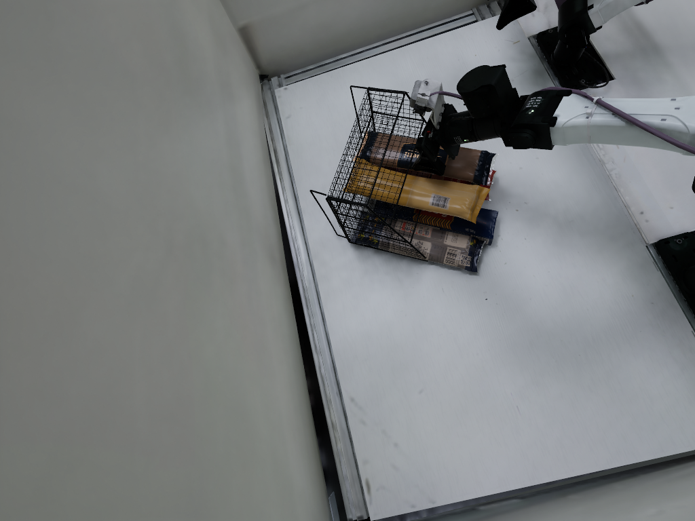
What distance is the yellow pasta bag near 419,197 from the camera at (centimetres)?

76.6 cm.

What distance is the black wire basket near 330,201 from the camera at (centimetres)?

69.3 cm.

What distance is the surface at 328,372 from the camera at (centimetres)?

82.1 cm.

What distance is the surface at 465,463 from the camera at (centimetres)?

71.0 cm.

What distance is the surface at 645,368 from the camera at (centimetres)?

70.8 cm.

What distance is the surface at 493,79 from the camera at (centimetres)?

55.6 cm.

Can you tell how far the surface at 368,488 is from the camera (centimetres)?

72.5 cm.

